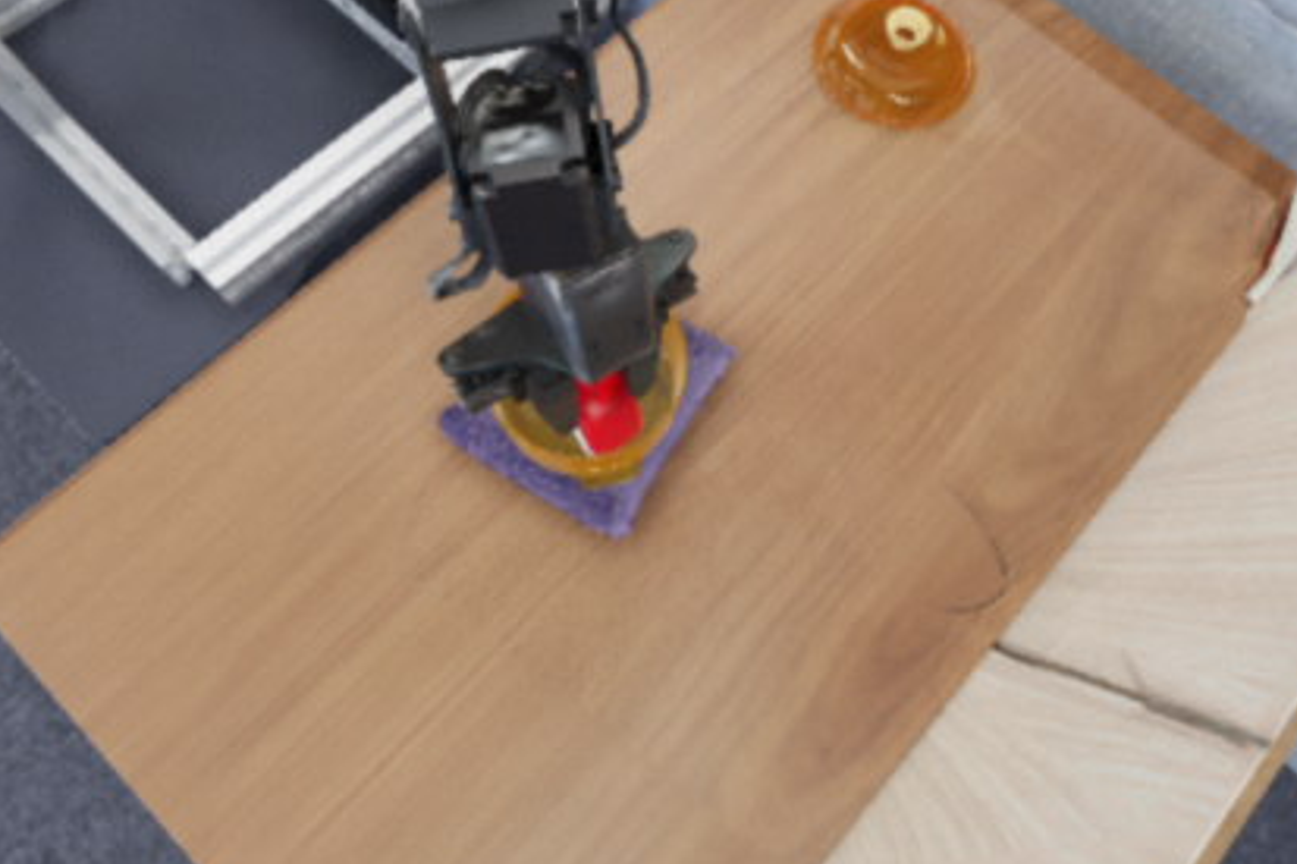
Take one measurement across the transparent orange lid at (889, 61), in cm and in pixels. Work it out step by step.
True size ≈ 8.6 cm
Edges: (813, 61), (975, 61)
Size in pixels = 975 - 813 = 162 px
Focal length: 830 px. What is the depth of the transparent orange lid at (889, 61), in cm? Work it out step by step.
Depth = focal length × true size / size in pixels = 830 × 8.6 / 162 = 44.1 cm
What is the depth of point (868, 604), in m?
0.363
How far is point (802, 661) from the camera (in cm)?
35.4
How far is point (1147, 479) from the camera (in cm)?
35.8
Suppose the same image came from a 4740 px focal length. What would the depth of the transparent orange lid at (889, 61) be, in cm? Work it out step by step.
Depth = focal length × true size / size in pixels = 4740 × 8.6 / 162 = 251.6 cm
